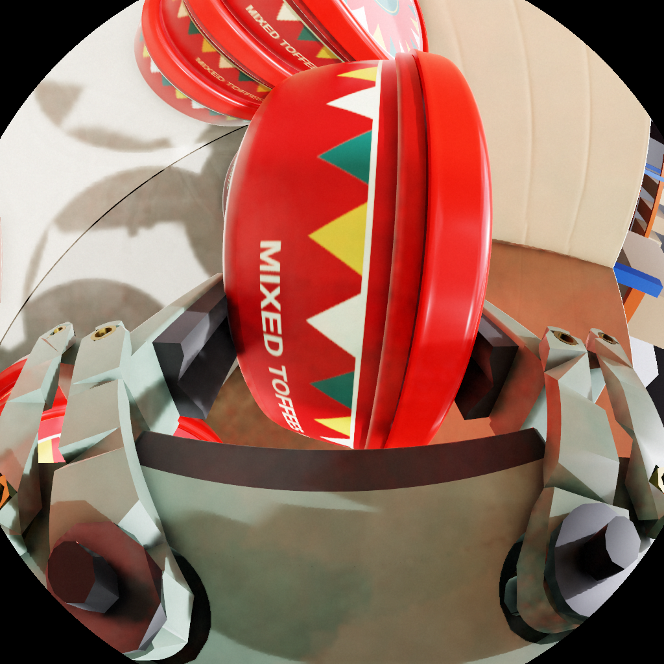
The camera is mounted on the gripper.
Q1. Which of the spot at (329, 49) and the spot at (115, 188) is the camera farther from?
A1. the spot at (115, 188)

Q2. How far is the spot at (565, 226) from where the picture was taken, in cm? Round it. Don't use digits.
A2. twenty-four centimetres

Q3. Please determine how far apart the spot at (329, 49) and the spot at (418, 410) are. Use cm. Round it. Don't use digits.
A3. twenty centimetres

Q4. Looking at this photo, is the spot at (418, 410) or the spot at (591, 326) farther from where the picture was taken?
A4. the spot at (591, 326)

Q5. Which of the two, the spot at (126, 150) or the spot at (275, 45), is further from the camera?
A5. the spot at (126, 150)

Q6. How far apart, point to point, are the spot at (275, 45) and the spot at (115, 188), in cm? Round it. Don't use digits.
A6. seventeen centimetres

